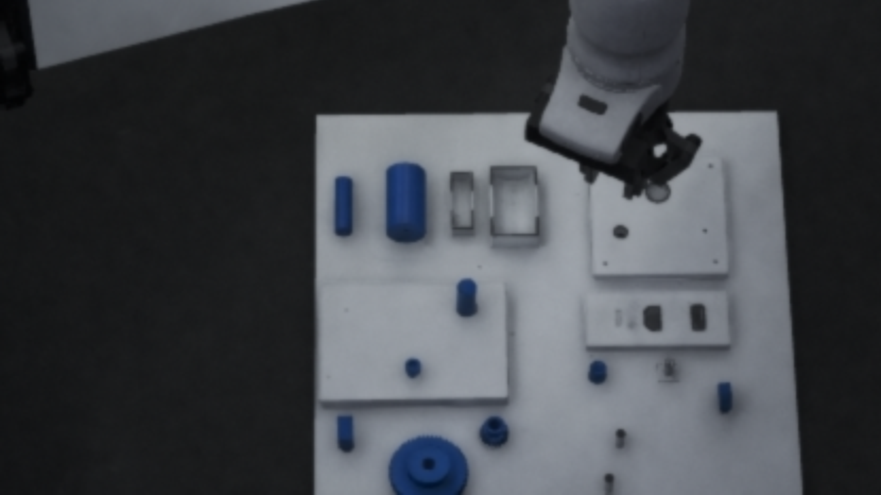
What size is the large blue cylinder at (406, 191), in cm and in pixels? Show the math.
Real size ≈ 6.6 cm
Edges: (406, 161), (406, 242)
Size in pixels = 242 - 161 = 81 px
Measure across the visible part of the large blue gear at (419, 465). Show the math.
Real size ≈ 6.1 cm
Edges: (389, 465), (466, 465)
Size in pixels = 466 - 389 = 77 px
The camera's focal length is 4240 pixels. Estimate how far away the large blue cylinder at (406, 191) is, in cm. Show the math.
Distance from the camera = focal length · real size / size in pixels = 4240 · 6.6 / 81 = 345.5 cm
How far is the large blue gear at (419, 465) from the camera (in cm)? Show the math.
Distance from the camera = focal length · real size / size in pixels = 4240 · 6.1 / 77 = 335.9 cm
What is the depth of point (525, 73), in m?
3.56
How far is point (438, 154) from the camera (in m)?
3.51
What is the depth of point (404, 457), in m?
3.36
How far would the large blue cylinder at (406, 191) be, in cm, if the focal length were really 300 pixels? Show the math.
Distance from the camera = focal length · real size / size in pixels = 300 · 6.6 / 81 = 24.4 cm
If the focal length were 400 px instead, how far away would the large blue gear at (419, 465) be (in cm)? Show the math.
Distance from the camera = focal length · real size / size in pixels = 400 · 6.1 / 77 = 31.7 cm
